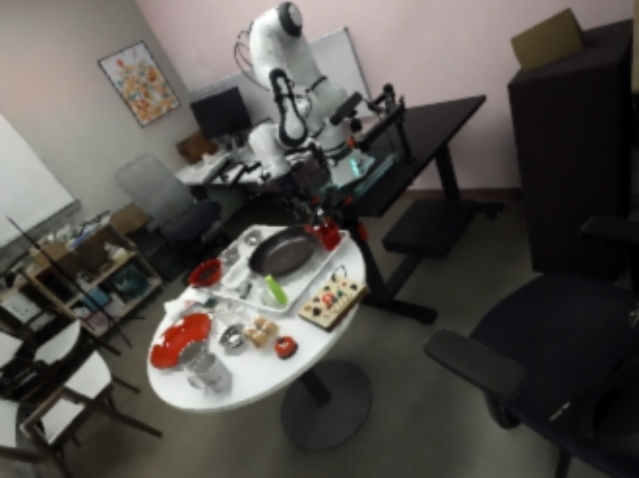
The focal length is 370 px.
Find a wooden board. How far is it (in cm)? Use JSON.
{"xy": [324, 312], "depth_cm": 116.4}
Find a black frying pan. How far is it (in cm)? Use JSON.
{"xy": [301, 246], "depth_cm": 157.6}
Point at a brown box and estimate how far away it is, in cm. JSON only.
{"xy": [554, 33], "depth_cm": 134.1}
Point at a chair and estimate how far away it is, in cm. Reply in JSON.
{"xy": [202, 211], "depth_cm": 316.0}
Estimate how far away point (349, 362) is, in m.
1.929
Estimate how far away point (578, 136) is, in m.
1.376
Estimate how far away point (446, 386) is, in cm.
162.8
